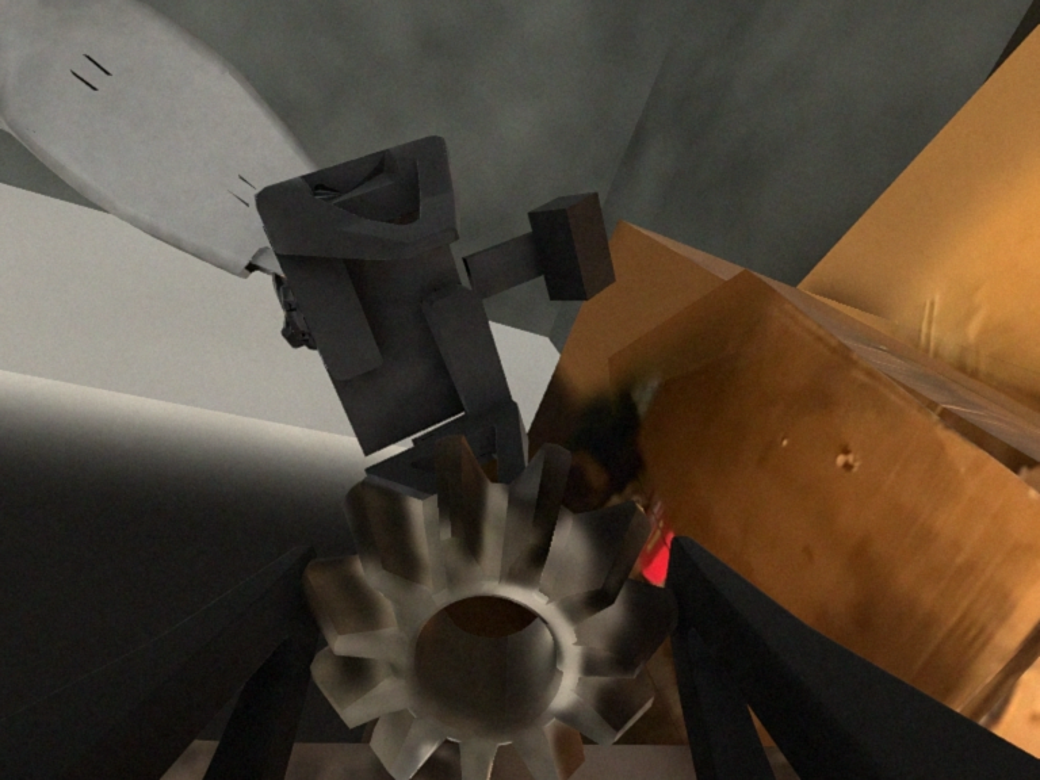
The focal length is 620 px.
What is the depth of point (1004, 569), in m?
0.395
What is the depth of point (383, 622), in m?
0.088
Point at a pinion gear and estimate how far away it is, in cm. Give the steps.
Location: (546, 689)
Opposite edges: (307, 607), (678, 607)
Apparent size = 678 - 307 = 371 px
Real size: about 5.6 cm
Distance from the camera = focal length * real size / apparent size = 620 * 5.6 / 371 = 9.4 cm
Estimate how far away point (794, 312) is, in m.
0.608
